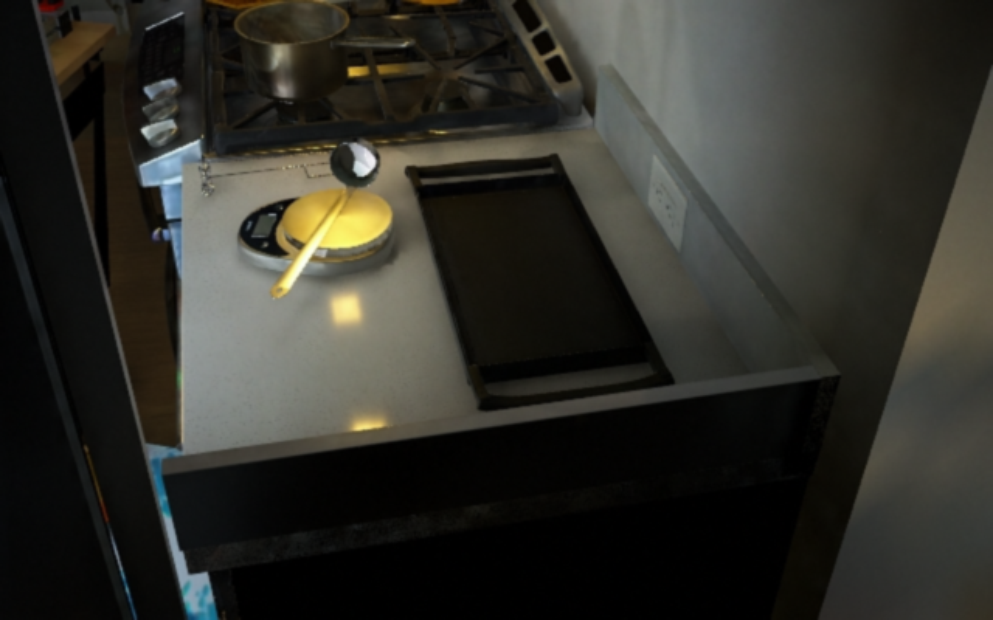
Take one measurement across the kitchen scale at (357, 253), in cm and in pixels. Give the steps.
Actual size ~ 7.7 cm
Opposite edges: (330, 229), (381, 263)
Size in the image = sqrt((381 - 330)**2 + (263 - 229)**2) = 61 px
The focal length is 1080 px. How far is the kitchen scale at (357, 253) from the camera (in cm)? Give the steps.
Depth = focal length * actual size / size in the image = 1080 * 7.7 / 61 = 136.3 cm
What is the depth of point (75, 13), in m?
2.071
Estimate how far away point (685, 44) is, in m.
1.353
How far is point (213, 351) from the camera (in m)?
1.239
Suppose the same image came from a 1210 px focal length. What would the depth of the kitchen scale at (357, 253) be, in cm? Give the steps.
Depth = focal length * actual size / size in the image = 1210 * 7.7 / 61 = 152.7 cm
